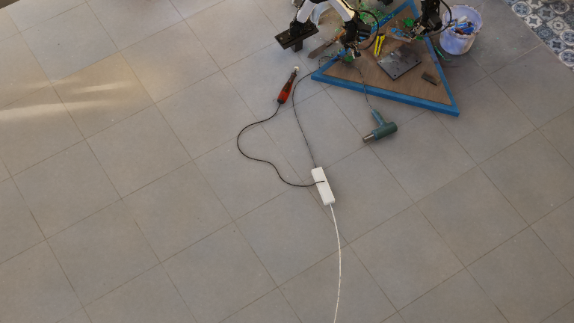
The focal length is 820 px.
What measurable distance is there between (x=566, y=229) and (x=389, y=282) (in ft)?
3.049

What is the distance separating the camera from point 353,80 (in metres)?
4.338

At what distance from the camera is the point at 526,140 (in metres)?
4.245

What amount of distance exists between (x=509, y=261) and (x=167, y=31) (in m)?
2.186

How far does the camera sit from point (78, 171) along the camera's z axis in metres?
4.094

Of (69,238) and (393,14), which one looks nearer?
(69,238)

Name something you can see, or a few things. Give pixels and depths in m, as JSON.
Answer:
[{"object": "wooden handled knife", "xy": [312, 56], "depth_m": 4.419}, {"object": "white bucket", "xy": [447, 41], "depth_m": 4.421}, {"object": "heat gun", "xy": [382, 130], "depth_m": 4.182}, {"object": "grey metal mould plate", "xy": [409, 60], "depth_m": 4.387}]

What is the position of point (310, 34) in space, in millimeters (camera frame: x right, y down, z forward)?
(126, -683, 4372)

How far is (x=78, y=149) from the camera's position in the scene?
4.155m

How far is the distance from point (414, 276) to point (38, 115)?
208.5 centimetres

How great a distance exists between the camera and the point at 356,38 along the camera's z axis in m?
4.295

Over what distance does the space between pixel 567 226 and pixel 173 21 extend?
2.358 meters

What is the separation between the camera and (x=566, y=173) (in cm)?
415.6

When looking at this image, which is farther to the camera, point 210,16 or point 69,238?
point 210,16

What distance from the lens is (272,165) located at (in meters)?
4.137

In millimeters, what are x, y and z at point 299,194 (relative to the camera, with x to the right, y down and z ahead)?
(61, 166, 4063)

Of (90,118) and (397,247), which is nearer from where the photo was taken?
(397,247)

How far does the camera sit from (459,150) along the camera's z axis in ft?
13.797
